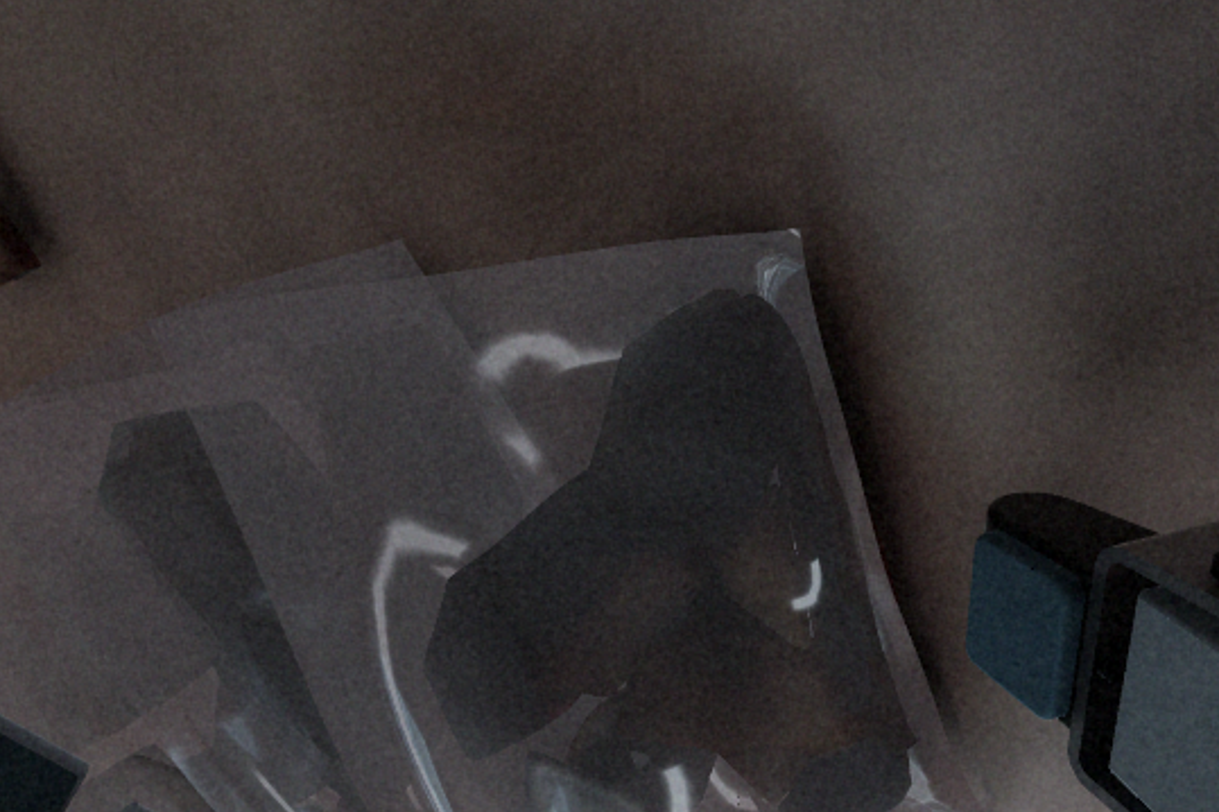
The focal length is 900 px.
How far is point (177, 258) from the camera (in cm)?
21.0
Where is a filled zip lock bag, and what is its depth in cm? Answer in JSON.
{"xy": [697, 731], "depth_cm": 14.2}
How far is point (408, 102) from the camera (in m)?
0.176
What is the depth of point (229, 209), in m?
0.200
